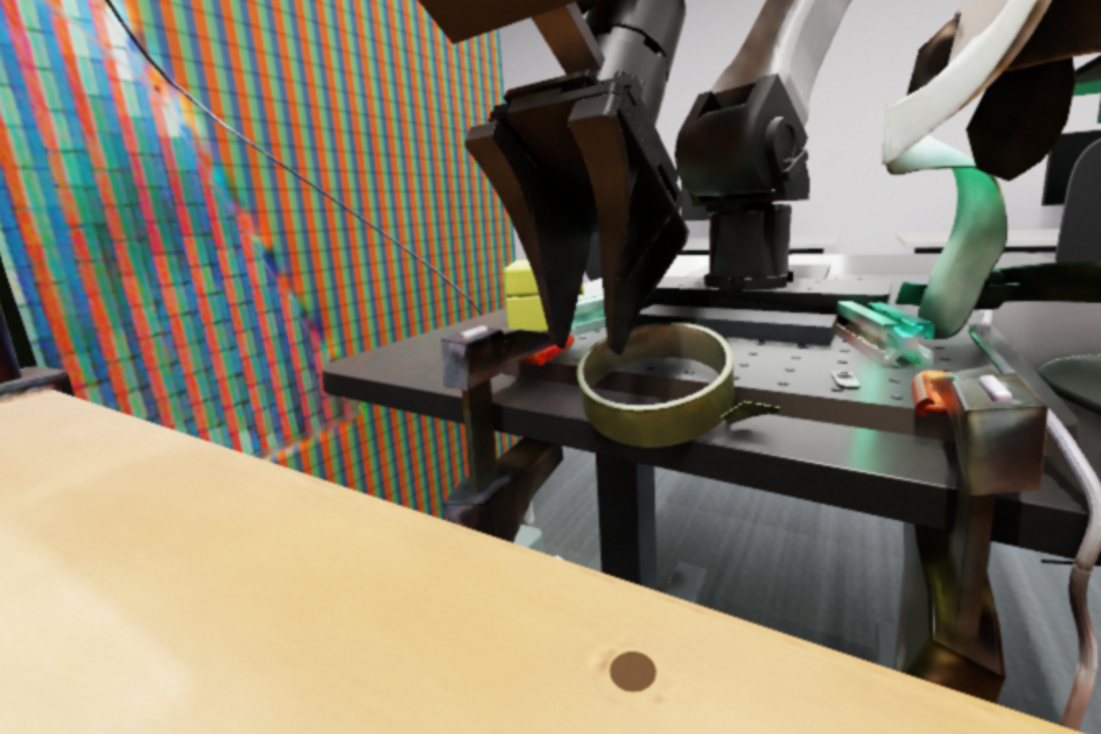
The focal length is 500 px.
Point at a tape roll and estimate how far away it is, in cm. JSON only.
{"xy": [642, 339], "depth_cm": 29.8}
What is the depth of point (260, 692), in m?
0.10
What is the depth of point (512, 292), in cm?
45.8
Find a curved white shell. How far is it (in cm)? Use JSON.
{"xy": [1040, 9], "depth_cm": 18.7}
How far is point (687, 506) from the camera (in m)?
1.62
